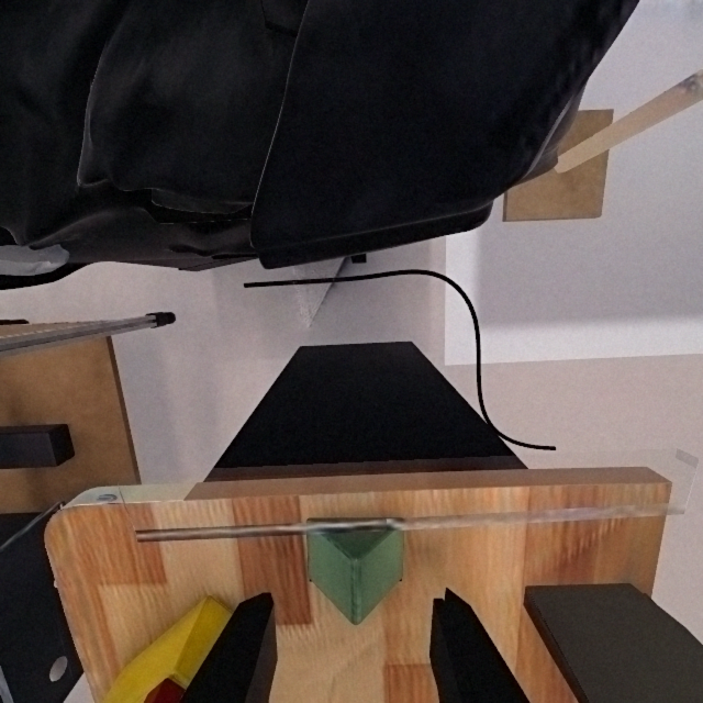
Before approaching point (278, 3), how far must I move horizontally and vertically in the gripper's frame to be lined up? 0.020 m left, 0.179 m up
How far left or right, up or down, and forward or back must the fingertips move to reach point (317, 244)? 0.012 m left, 0.119 m up, 0.024 m forward
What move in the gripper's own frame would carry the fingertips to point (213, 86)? 0.043 m left, 0.167 m up, 0.030 m forward
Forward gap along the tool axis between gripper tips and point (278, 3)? 0.018 m
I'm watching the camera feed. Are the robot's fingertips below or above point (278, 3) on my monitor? below
